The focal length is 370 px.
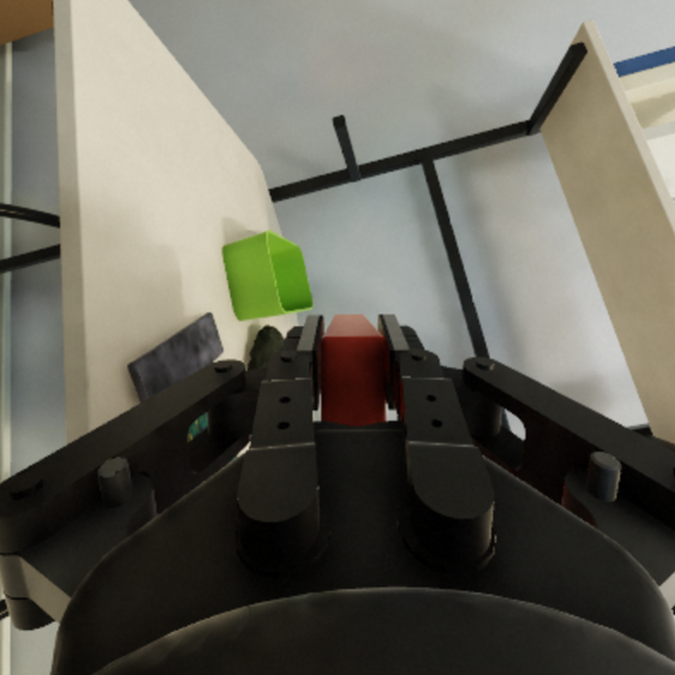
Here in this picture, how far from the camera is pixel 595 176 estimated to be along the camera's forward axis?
47.8 centimetres

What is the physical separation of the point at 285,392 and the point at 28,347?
0.959 metres

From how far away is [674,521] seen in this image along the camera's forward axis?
7.1 cm

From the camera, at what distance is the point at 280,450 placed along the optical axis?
0.069 metres

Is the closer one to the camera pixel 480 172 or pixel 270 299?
pixel 270 299

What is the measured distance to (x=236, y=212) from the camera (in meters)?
0.473

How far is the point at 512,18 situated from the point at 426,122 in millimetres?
284

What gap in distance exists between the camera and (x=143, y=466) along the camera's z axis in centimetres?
8.8

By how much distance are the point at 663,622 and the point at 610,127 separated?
56.1 cm

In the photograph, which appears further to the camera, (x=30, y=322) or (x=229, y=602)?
(x=30, y=322)

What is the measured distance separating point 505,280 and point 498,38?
497mm

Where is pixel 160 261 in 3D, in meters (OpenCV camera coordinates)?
(-0.145, -0.069, 0.299)

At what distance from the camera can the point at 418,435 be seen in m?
0.076

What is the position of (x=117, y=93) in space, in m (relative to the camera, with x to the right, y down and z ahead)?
(-0.178, -0.201, 0.268)

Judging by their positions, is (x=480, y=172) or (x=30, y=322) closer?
(x=480, y=172)

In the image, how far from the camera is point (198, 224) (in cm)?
36.9

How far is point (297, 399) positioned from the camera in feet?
0.288
